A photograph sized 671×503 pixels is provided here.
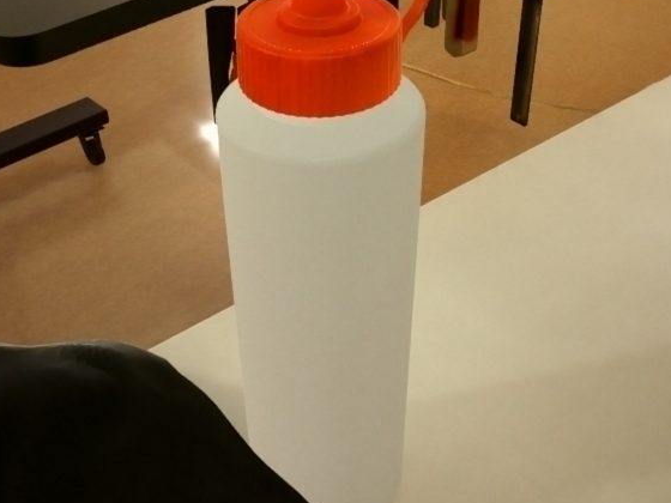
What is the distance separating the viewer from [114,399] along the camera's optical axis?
0.887ft

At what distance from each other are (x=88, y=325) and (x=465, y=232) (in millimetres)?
1171

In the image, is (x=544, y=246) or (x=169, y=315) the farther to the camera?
(x=169, y=315)

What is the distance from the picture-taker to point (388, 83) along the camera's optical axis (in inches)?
9.25

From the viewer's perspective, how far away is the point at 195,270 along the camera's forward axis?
1637 millimetres

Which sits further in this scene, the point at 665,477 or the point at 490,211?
the point at 490,211

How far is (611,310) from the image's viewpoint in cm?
41.4

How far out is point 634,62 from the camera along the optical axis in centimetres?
220.5

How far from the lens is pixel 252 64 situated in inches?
9.06

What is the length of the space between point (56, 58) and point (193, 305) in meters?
1.105

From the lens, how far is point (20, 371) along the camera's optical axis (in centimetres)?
28.8

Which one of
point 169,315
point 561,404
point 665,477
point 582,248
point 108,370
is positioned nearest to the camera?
point 108,370

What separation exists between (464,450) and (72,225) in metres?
1.477

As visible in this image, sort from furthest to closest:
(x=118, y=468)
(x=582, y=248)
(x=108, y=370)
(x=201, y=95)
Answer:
1. (x=201, y=95)
2. (x=582, y=248)
3. (x=108, y=370)
4. (x=118, y=468)

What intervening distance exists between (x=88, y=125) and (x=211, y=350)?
1503 millimetres

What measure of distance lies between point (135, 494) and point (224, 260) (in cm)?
141.2

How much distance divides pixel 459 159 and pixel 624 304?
1.499 meters

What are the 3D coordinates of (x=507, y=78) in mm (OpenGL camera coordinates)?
(377, 380, -2152)

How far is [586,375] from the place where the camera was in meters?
0.385

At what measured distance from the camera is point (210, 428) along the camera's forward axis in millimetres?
266

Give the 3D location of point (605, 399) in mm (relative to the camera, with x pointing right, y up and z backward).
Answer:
(102, -56, -376)

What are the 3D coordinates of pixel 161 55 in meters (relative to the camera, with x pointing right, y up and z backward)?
(-0.405, 0.456, -2.249)

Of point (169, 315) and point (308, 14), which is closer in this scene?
point (308, 14)
